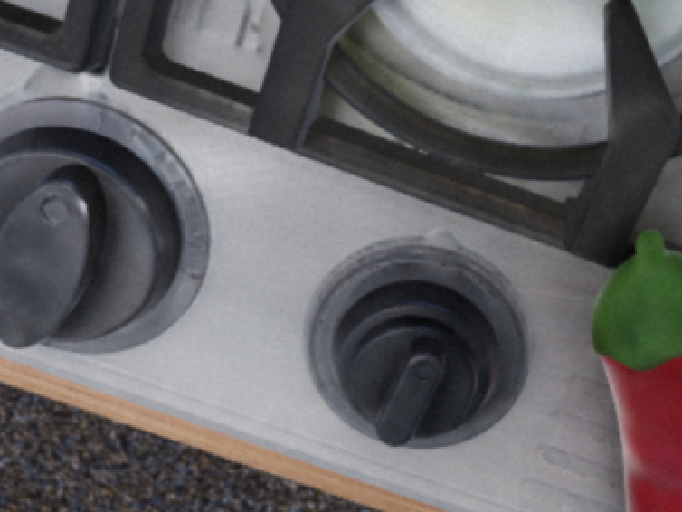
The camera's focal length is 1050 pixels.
<question>What depth does the camera see the stove knob at (49, 221) at? A rough figure will do.</question>
<answer>Approx. 0.21 metres</answer>
<question>Which one is closer to the lens, the red pepper at (657, 386) or the surface at (360, 236), in this image?</question>
<answer>The red pepper at (657, 386)</answer>
<question>Based on this photo, what's the distance between the red pepper at (657, 386) and the stove knob at (49, 221)? A rough figure will do.</question>
<answer>Approx. 0.12 metres</answer>
<question>Taking 0.6 metres as the threshold, is the surface at (246, 330) beyond it from the camera?</question>
<answer>No</answer>
<question>how far apart the surface at (520, 87) and the surface at (681, 315)
A rough figure will do.</question>
<answer>Approx. 0.05 metres</answer>
<question>Quick one: the surface at (236, 333) or the surface at (681, 315), which is farther out from the camera?</question>
<answer>The surface at (236, 333)</answer>
<question>Length of the straight line joining the surface at (360, 236) and the surface at (236, 333)? A rough figure will do.</question>
<answer>Approx. 0.04 metres</answer>
<question>Estimate the real-world distance between the surface at (590, 125) and the surface at (246, 330). A rough figure will do.</question>
<answer>Approx. 0.09 metres</answer>
